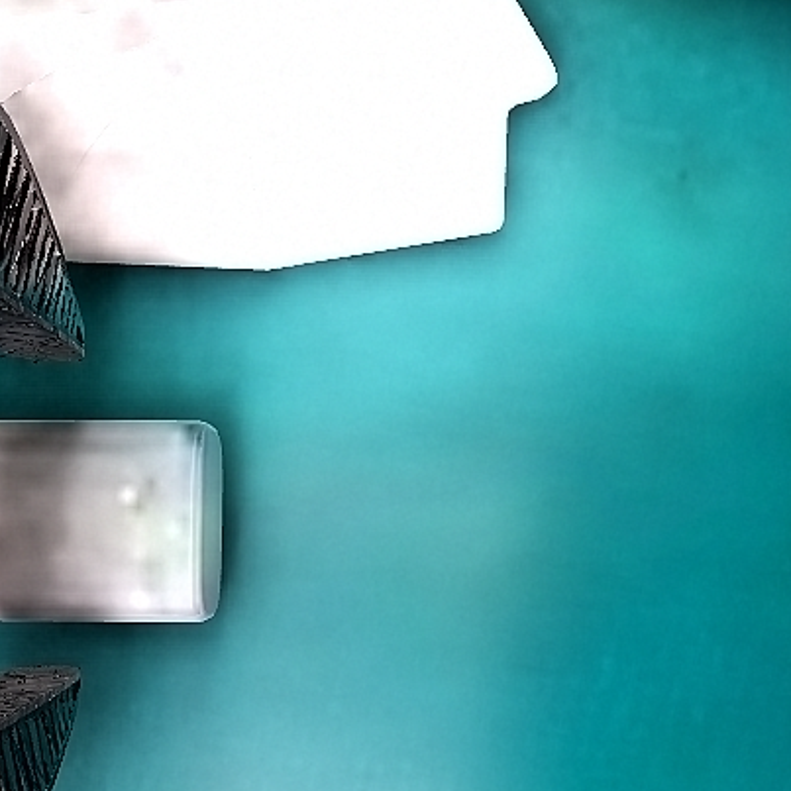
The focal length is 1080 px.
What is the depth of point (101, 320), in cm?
20.4
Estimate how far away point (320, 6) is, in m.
0.189
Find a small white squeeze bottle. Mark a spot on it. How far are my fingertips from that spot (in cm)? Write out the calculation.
Where the fingertips would meet: pixel (68, 513), depth ≈ 19.8 cm
Small white squeeze bottle: pixel (89, 487), depth ≈ 18.6 cm
Ahead = object depth - fingertip depth = 18.6 - 19.8 = -1.2 cm
Right of the fingertips ≈ 0.8 cm
Down from the fingertips ≈ -0.4 cm
Straight-line distance = sqrt(ahead^2 + right^2 + down^2) = sqrt((-1.2)^2 + 0.8^2 + (-0.4)^2) = 1.5 cm
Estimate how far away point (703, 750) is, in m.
0.204
